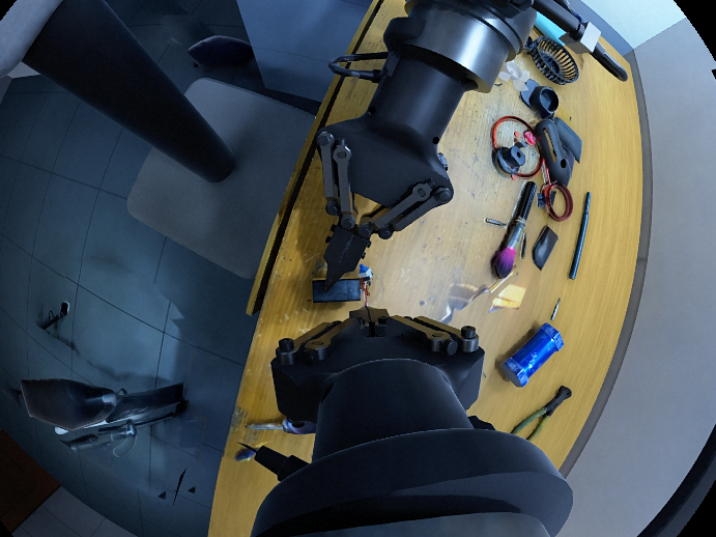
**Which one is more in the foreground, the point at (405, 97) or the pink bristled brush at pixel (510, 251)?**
It's the point at (405, 97).

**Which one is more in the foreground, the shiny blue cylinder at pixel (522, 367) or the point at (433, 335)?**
It's the point at (433, 335).

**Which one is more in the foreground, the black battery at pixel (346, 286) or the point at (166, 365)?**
It's the black battery at pixel (346, 286).

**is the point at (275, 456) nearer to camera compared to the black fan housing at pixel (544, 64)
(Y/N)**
Y

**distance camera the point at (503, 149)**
Close to 26.4 centimetres.

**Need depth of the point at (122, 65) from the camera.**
Roughly 24.4 centimetres from the viewpoint.

